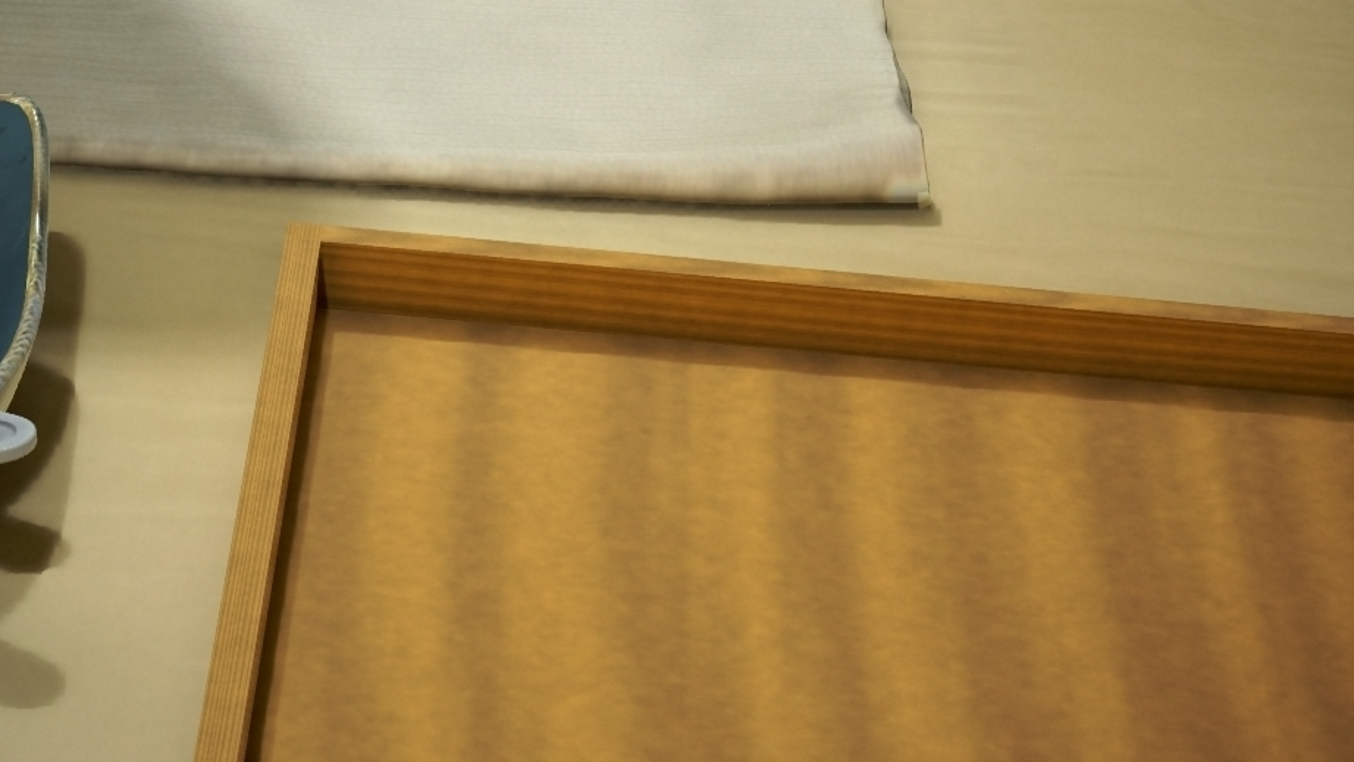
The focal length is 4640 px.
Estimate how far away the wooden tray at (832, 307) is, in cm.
107.5
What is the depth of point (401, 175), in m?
1.115
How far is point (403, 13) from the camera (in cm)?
119.0
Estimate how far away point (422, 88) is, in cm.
114.9
